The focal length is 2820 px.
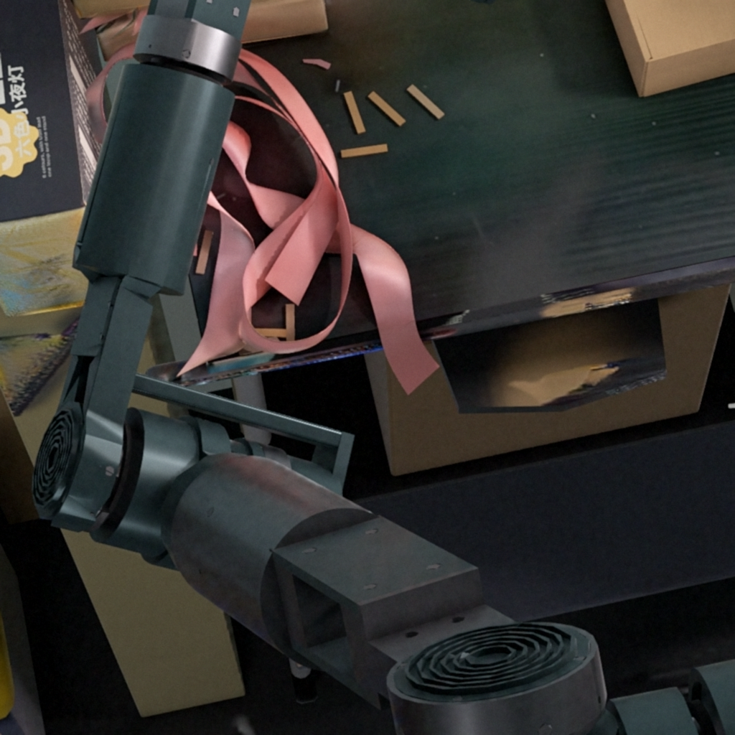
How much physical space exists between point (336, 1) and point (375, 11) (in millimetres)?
24

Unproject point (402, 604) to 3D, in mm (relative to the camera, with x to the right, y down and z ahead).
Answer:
(13, 86, 1023)

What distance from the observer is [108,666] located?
265.0cm

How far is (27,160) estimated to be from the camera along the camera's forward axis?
60.20 inches

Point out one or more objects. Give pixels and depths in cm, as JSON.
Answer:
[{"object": "pink ribbon", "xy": [217, 334], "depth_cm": 156.6}]

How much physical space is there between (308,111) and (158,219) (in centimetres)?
35.4

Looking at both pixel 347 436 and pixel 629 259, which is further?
pixel 629 259

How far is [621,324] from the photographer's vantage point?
172.3 centimetres

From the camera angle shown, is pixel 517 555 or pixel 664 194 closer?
pixel 664 194

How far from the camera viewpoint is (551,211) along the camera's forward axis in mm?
1594

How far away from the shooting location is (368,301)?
157.8cm

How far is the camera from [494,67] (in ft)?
5.335

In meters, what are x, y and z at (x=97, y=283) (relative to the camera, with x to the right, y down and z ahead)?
(-0.122, -0.038, 1.282)

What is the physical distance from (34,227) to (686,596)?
1.262 m

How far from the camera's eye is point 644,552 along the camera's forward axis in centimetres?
237.5

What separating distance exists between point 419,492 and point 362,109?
821 millimetres

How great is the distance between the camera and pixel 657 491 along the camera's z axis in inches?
94.23

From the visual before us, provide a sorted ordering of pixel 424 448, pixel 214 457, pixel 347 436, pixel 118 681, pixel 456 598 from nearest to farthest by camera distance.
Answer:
pixel 456 598 → pixel 214 457 → pixel 347 436 → pixel 424 448 → pixel 118 681
